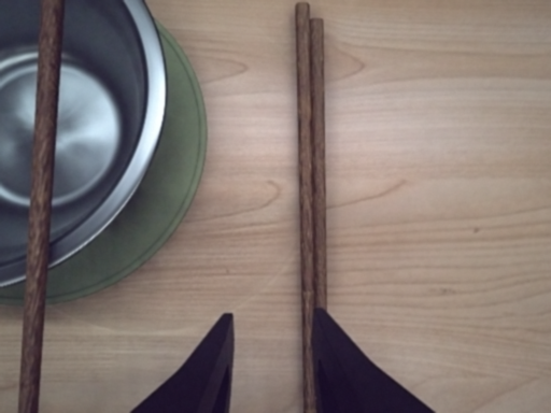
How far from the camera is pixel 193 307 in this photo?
0.164 metres

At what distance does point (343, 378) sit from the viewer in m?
0.068

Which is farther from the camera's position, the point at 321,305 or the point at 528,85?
the point at 528,85

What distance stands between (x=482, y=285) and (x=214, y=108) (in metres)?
0.160

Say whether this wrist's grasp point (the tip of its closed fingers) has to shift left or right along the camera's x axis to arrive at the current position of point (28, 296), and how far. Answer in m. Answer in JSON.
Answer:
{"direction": "left", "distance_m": 0.075}

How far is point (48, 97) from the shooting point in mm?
112

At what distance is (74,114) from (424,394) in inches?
8.43

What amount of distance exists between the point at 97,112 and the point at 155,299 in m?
0.094

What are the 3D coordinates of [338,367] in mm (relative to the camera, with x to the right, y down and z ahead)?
(13, 34, 72)

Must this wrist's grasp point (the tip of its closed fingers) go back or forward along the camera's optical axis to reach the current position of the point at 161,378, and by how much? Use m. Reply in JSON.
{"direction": "forward", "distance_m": 0.051}

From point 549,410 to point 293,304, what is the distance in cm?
13.3

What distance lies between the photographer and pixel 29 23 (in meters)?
0.155

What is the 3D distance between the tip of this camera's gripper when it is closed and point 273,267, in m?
0.059

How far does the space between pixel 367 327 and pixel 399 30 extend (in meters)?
0.154

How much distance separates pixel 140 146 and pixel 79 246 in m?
0.039

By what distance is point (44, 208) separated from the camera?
109mm

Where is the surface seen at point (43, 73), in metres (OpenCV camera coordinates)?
(-0.076, -0.043, 0.112)

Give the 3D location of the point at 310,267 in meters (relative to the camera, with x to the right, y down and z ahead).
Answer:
(0.016, 0.029, 0.161)

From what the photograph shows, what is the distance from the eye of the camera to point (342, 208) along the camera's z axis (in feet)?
0.561

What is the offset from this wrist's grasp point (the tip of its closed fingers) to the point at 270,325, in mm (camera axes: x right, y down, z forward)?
(-1, 19, 55)

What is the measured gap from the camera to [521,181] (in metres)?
0.175

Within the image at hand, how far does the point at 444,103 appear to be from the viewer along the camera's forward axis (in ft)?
0.584

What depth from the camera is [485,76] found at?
180 millimetres
